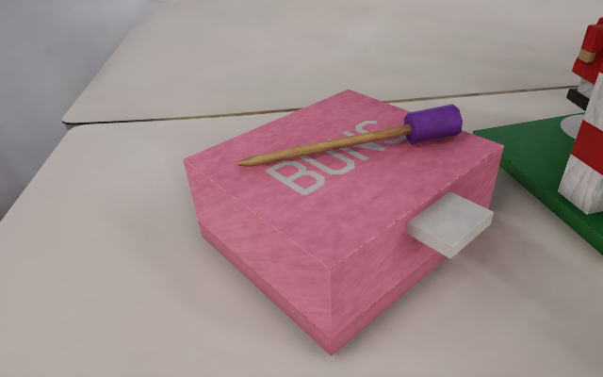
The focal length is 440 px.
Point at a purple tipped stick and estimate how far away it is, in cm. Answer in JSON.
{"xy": [426, 123], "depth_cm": 18.3}
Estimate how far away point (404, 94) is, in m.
0.345
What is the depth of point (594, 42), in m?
0.241
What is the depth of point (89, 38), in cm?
68.1
